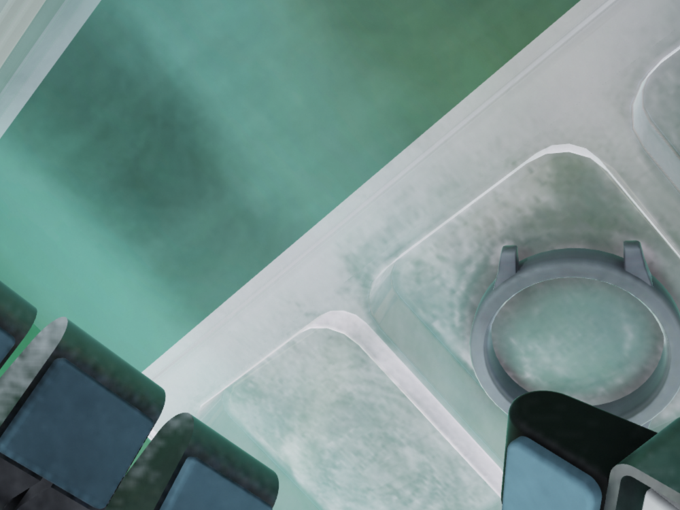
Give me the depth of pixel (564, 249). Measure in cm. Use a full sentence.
Seen from the camera, pixel (564, 249) lies at a depth of 17.4 centimetres.

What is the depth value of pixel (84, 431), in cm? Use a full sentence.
Relative to the camera, pixel (84, 431) sits at a depth of 12.6 centimetres.

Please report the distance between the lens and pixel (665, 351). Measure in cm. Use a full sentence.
From where the picture was taken, pixel (665, 351) is about 17.4 centimetres away.

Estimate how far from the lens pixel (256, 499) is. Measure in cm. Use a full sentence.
Measured from the camera, pixel (256, 499) is 14.4 centimetres away.

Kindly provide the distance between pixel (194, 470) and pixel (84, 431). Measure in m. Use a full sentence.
Pixel (194, 470) and pixel (84, 431) are 0.022 metres apart.

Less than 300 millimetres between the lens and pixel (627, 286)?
Yes

